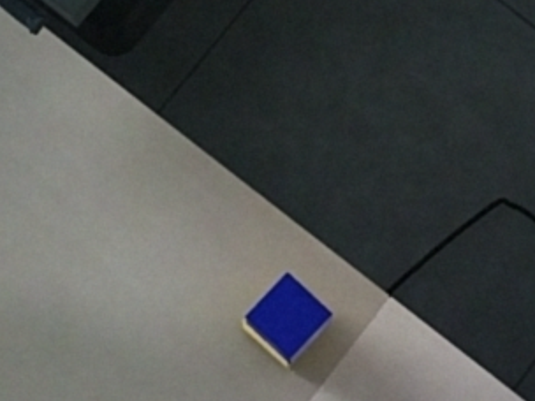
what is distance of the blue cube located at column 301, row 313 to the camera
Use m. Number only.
2.31
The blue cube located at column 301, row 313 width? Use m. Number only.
0.06
